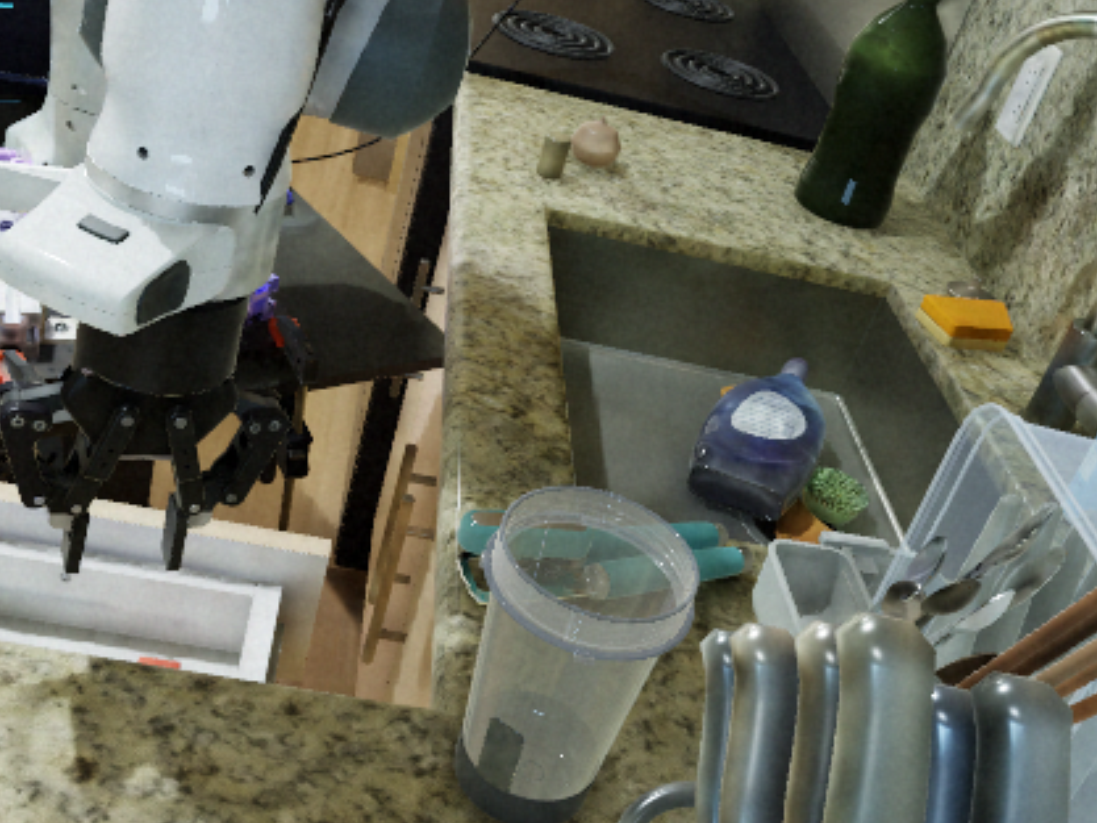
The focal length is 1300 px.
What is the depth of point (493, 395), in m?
1.01
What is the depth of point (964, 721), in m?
0.37
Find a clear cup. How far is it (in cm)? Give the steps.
Position in the image: (622, 566)
Opposite edges: (463, 791), (637, 505)
Size in pixels = sqrt((637 - 463)^2 + (791 - 505)^2) = 335 px
Actual size: about 17.2 cm
Distance = focal length * actual size / size in pixels = 1300 * 17.2 / 335 = 66.7 cm
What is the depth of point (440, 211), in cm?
178.1
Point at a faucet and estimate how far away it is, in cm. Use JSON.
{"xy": [1087, 353], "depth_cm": 113.8}
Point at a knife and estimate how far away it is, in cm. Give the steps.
Position in the image: (872, 661)
Opposite edges: (826, 797), (925, 803)
Size in pixels = sqrt((925 - 826)^2 + (803 - 797)^2) = 99 px
Actual size: about 2.5 cm
Distance = focal length * actual size / size in pixels = 1300 * 2.5 / 99 = 32.8 cm
